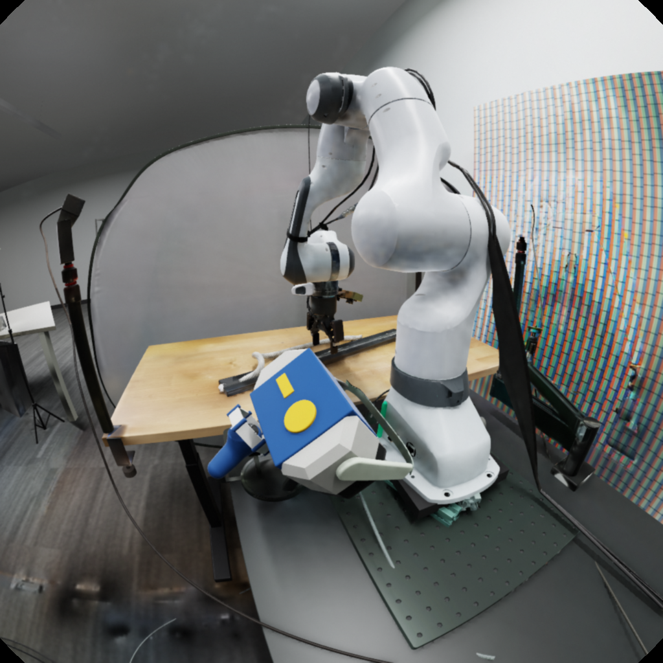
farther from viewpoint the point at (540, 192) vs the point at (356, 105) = the point at (540, 192)
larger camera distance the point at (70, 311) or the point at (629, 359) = the point at (629, 359)
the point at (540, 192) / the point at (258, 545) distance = 139.4 centimetres
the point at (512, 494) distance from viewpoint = 38.5 centimetres
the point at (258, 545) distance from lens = 33.9 centimetres
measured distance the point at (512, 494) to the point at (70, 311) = 84.8 centimetres
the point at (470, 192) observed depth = 155.0 centimetres
